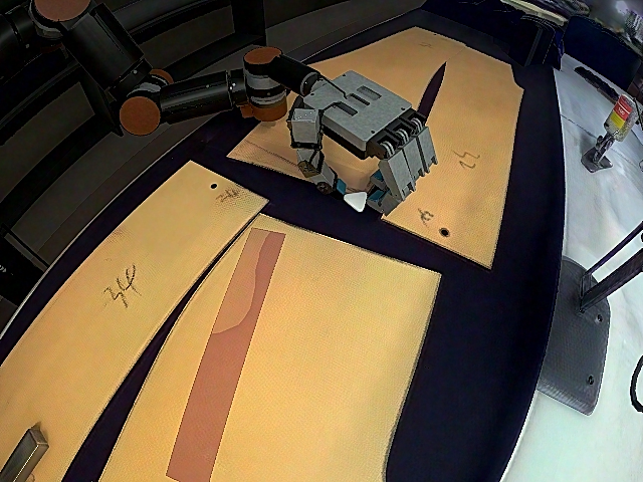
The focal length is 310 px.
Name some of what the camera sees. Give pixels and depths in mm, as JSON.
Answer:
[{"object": "metal bar weight", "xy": [39, 439], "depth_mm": 233}, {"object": "reddish-brown translucent strip", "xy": [256, 276], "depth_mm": 406}, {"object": "dark fabric sheet", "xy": [480, 318], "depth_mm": 380}]

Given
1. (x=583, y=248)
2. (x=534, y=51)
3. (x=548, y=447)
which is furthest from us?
(x=534, y=51)

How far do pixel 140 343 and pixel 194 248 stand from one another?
161 mm

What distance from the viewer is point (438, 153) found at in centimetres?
56.1

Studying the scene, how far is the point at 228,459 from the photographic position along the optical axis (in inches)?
10.97

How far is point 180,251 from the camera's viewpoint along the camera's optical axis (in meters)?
0.42

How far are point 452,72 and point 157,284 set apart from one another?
950 millimetres

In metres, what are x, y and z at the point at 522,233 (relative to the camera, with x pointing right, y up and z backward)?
(0.350, 0.013, -0.452)

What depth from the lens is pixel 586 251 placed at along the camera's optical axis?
0.45 metres

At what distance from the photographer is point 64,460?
23.5cm

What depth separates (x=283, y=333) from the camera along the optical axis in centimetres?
36.7

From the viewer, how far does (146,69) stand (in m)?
0.45

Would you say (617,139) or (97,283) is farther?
(617,139)

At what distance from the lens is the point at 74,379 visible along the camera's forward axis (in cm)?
30.5

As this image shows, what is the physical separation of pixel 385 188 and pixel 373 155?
0.317 feet

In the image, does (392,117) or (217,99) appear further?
(217,99)

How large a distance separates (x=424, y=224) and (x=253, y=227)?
26.4cm

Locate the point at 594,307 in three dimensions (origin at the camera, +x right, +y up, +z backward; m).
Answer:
(0.460, -0.113, -0.363)
